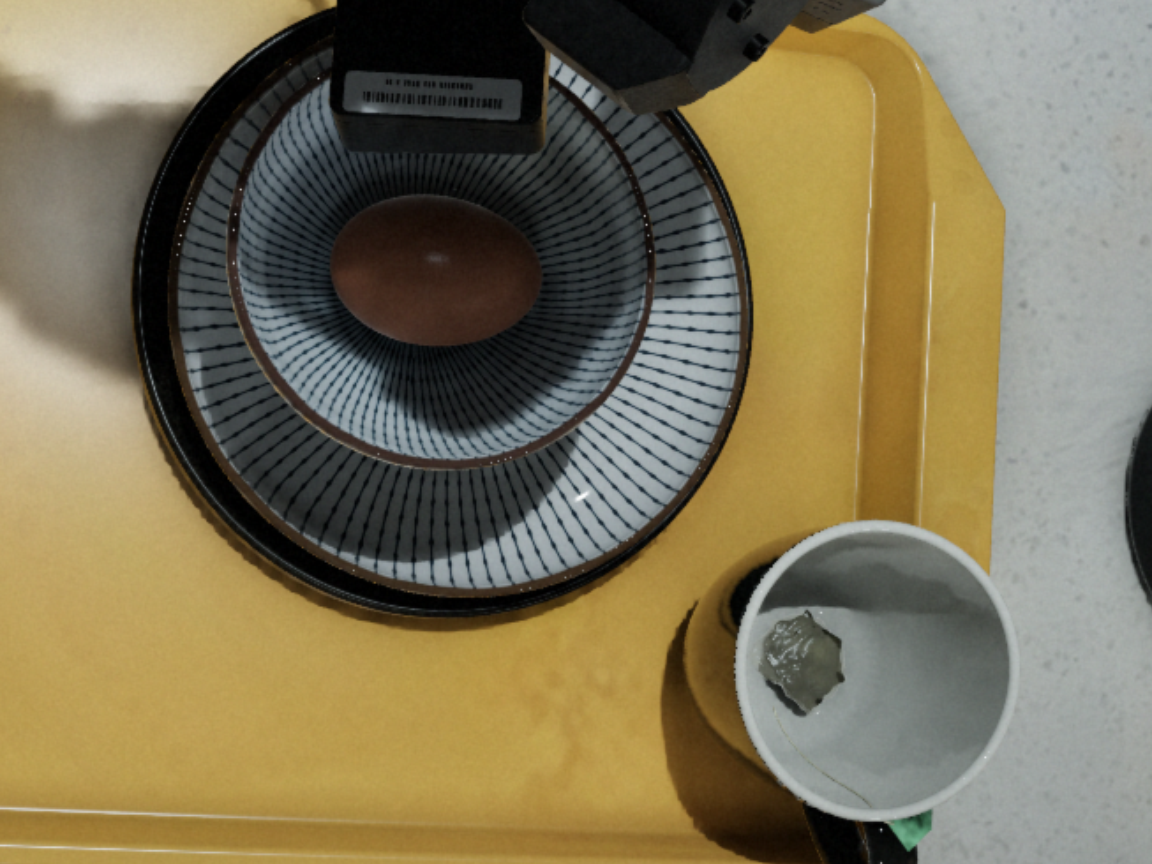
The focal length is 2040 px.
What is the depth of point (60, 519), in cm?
63.5
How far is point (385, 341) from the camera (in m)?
0.591
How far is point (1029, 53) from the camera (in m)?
0.736
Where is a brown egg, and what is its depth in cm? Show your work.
Pixel: (473, 251)
Endpoints: (330, 269), (541, 269)
Apparent span = 541 - 330 = 211 px
Actual span ≈ 5.9 cm
Distance = focal length · actual span / apparent span = 2040 · 5.9 / 211 = 57.0 cm
